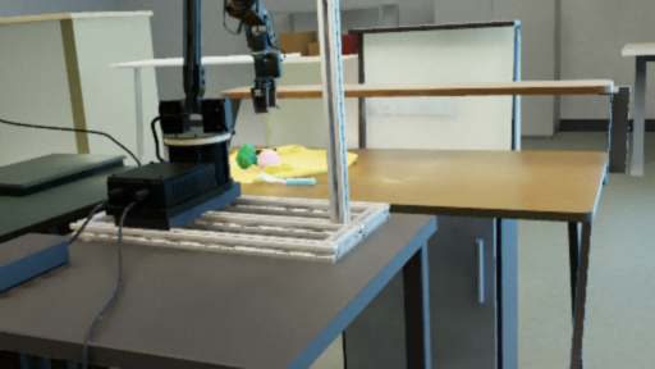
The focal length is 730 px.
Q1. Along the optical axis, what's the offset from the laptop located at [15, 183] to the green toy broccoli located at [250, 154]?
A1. -0.32 meters

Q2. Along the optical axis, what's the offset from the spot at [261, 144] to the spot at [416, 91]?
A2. -1.25 meters

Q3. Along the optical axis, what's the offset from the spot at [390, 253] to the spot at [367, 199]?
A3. 0.29 meters

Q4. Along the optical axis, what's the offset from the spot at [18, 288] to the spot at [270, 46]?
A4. 0.55 meters

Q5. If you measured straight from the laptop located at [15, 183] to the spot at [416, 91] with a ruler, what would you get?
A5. 0.95 meters

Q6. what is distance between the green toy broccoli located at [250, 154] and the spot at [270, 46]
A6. 0.20 meters

